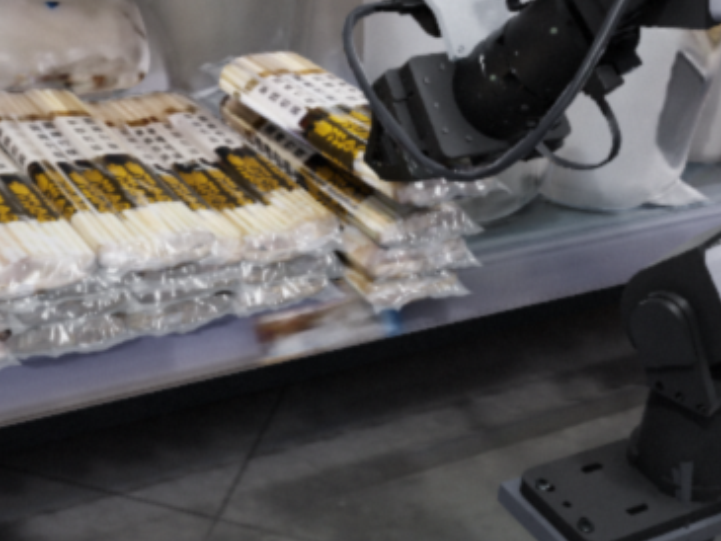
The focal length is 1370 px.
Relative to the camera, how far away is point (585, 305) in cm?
130.7

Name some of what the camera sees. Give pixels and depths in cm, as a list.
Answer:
- chopstick pack (111,192): 84.7 cm

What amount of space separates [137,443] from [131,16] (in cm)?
32.0

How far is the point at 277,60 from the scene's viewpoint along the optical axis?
39.82 inches

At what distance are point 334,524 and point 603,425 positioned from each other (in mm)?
275

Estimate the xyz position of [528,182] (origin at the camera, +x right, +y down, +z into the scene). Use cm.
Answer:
(13.1, -6.9, 106.7)

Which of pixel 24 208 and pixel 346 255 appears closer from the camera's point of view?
pixel 24 208

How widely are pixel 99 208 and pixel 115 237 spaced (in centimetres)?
3.5

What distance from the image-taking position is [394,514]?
39.88 inches

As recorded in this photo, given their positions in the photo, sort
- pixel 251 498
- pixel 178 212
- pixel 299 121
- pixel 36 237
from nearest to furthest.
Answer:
1. pixel 36 237
2. pixel 178 212
3. pixel 299 121
4. pixel 251 498

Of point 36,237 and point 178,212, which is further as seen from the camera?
point 178,212

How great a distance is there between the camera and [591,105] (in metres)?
1.081

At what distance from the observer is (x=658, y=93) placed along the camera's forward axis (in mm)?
1072

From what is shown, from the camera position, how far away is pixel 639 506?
2.479ft

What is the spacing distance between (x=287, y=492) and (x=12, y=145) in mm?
327

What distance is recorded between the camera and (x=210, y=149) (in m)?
0.966

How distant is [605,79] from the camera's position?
2.375 feet

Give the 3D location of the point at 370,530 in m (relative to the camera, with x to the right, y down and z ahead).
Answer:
(0.007, 0.190, 0.994)
